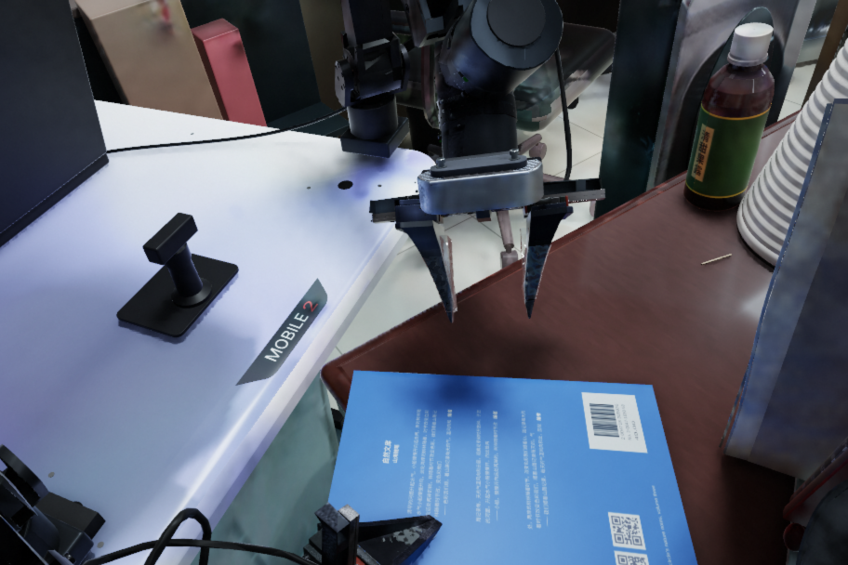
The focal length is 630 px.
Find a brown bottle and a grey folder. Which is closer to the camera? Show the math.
Brown bottle: pixel (729, 130), depth ≈ 57.8 cm
Grey folder: pixel (819, 201), depth ≈ 24.0 cm
Compare the depths: 24.0 < 57.8
Answer: grey folder
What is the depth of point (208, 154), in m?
0.879
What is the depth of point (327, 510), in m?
0.323
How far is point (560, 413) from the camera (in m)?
0.468
